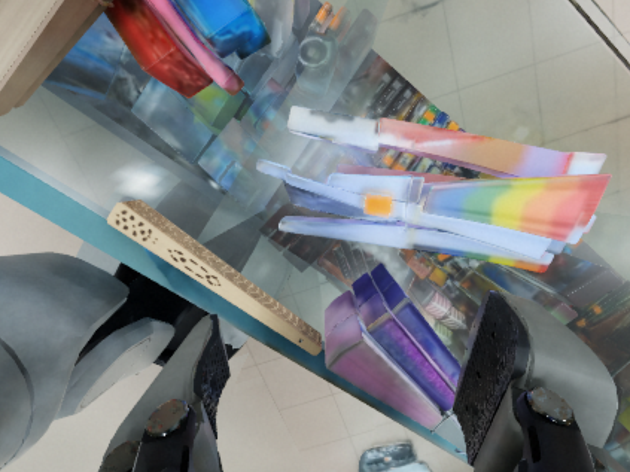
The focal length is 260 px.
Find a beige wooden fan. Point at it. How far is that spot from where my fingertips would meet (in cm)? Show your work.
Where the fingertips would meet: at (346, 311), depth ≈ 11.5 cm
Beige wooden fan: at (213, 271), depth ≈ 21.7 cm
Ahead = object depth - fingertip depth = 21.7 - 11.5 = 10.2 cm
Right of the fingertips ≈ -10.6 cm
Down from the fingertips ≈ -0.6 cm
Total distance = sqrt(ahead^2 + right^2 + down^2) = sqrt(10.2^2 + (-10.6)^2 + (-0.6)^2) = 14.7 cm
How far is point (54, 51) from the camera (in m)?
0.137
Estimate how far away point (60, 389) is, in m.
0.312
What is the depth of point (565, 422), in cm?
5.1
